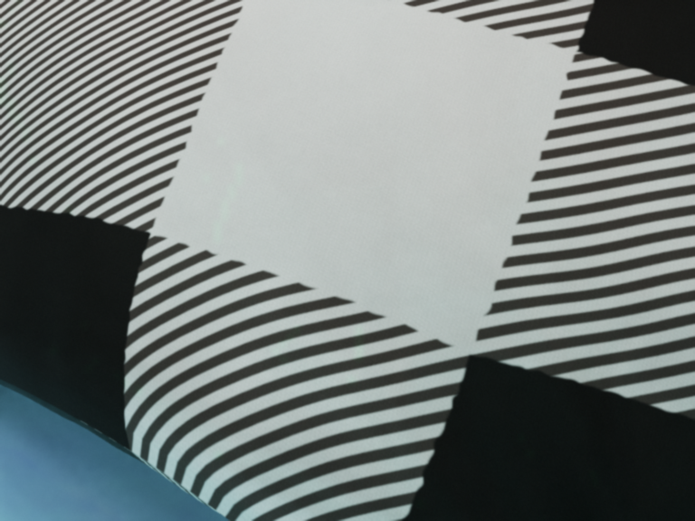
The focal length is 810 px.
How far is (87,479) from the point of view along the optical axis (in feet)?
0.808

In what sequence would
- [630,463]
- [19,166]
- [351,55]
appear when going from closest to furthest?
[630,463], [351,55], [19,166]

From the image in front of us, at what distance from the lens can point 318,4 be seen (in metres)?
0.181

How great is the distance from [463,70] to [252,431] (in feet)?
0.286

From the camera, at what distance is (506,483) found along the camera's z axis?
15.6cm

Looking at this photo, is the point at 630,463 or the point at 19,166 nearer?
the point at 630,463

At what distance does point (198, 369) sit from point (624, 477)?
0.087m

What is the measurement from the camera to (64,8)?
0.676 ft

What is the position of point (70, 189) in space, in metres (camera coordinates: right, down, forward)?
(-0.067, -0.017, 0.193)

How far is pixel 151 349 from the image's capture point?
0.175m

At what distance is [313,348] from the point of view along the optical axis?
0.161 metres

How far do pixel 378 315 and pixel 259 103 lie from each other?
0.055 metres

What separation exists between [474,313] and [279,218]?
0.147 ft

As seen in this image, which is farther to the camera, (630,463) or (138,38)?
(138,38)

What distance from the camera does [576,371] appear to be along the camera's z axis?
6.03 inches

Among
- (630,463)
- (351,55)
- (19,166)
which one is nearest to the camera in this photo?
(630,463)

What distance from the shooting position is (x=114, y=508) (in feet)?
0.777

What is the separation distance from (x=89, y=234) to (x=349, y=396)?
2.94 inches

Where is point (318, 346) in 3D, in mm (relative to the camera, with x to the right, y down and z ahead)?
(-6, 17, 161)

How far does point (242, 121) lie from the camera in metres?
0.177

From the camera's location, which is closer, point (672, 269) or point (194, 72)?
point (672, 269)

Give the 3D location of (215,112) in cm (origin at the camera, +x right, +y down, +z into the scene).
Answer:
(-2.9, -3.3, 18.0)
